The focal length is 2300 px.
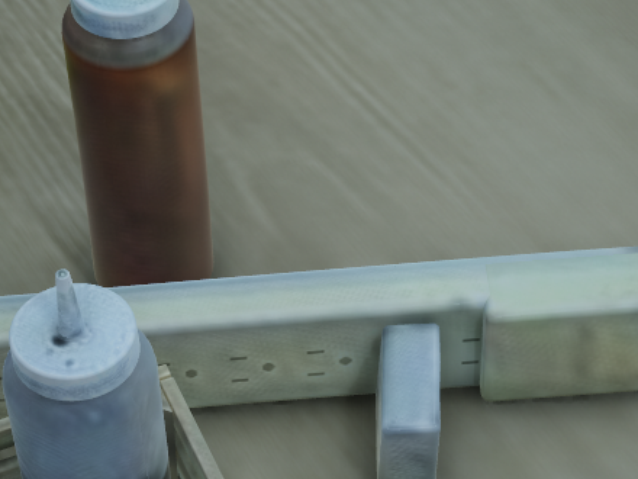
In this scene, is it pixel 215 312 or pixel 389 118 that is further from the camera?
pixel 389 118

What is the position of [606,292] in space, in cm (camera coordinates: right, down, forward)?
(10.6, 1.9, 84.6)

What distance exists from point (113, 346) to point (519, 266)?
21.3 cm

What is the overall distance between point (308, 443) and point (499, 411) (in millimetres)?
74

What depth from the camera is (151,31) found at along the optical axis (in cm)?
81.0

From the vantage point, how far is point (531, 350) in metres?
0.854

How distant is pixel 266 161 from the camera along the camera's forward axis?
968 mm

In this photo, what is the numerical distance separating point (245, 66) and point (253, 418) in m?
0.197

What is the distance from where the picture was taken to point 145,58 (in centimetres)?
81.2

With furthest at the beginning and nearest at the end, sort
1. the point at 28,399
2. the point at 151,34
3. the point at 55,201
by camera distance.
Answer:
the point at 55,201
the point at 151,34
the point at 28,399

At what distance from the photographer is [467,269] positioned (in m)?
0.855

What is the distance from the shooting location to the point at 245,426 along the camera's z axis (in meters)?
0.872

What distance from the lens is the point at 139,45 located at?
81.1 cm

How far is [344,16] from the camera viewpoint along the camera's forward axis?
1.029m

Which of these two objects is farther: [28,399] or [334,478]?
[334,478]

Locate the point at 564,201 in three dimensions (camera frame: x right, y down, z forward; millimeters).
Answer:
(101, -16, 948)

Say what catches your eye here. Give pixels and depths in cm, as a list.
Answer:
- white power strip [519, 330]: 84.5 cm
- plug adapter [402, 362]: 83.5 cm
- red brown sauce bottle [152, 230]: 87.4 cm
